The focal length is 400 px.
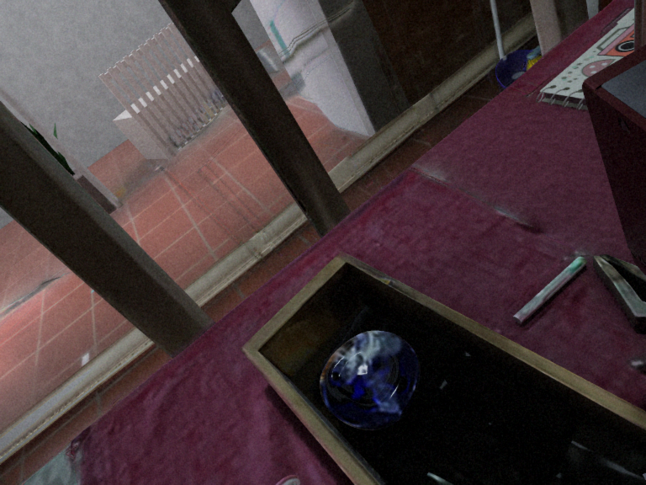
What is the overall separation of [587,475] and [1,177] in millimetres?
436

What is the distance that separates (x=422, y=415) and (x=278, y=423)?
0.114 m

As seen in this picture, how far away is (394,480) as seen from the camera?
0.210 meters

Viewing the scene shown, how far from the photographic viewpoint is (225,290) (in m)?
1.702

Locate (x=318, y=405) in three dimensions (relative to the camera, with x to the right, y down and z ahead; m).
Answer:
(-0.003, 0.104, 0.258)

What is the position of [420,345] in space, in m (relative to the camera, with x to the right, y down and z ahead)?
(0.053, 0.056, 0.218)

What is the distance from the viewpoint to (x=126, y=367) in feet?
5.376

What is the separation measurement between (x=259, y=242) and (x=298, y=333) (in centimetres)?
149.7

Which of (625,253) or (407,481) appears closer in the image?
(407,481)

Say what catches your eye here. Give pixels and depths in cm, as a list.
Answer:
- small stick (545, 292): 24.2 cm

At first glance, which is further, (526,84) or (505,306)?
(526,84)

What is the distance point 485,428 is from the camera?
179mm

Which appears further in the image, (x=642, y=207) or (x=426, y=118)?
(x=426, y=118)

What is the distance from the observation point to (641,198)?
4.30 inches

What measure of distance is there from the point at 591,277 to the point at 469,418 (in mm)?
126

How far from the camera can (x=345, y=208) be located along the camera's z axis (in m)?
0.479

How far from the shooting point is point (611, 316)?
0.223 metres

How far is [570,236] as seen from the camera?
0.880ft
